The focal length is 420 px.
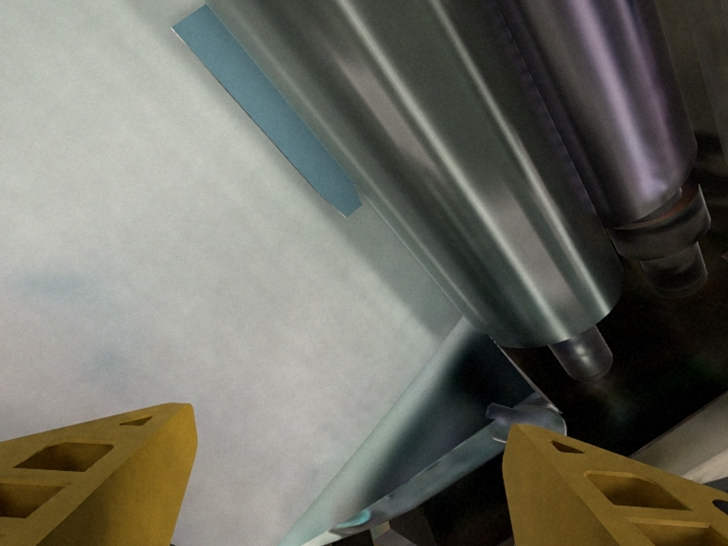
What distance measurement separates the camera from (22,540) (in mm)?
46

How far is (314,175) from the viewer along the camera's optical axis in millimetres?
194

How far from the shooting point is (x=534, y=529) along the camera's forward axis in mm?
79

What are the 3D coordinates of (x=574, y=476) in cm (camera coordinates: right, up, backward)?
(3.4, -3.3, -6.9)

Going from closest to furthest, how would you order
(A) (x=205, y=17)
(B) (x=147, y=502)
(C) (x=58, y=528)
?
(C) (x=58, y=528)
(B) (x=147, y=502)
(A) (x=205, y=17)

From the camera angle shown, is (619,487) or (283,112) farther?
(283,112)

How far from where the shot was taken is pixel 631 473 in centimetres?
7.2

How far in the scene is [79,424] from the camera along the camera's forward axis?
7.5cm

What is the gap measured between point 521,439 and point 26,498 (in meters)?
0.09

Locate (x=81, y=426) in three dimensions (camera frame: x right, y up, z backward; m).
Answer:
(-0.052, -0.028, -0.075)

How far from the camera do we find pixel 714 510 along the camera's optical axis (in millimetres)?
62

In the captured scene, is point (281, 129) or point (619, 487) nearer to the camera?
point (619, 487)

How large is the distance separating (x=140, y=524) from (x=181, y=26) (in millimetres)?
165

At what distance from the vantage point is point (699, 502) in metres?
0.06

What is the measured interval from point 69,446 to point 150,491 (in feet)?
0.05

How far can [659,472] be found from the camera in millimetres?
73

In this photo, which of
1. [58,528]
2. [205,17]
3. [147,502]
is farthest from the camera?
[205,17]

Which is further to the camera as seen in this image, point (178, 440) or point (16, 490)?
point (178, 440)

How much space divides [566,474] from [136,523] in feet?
0.23

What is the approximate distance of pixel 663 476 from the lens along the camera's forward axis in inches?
2.82

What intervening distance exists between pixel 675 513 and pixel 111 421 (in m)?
0.09

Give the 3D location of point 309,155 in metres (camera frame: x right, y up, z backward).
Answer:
(-0.026, 0.055, -0.191)
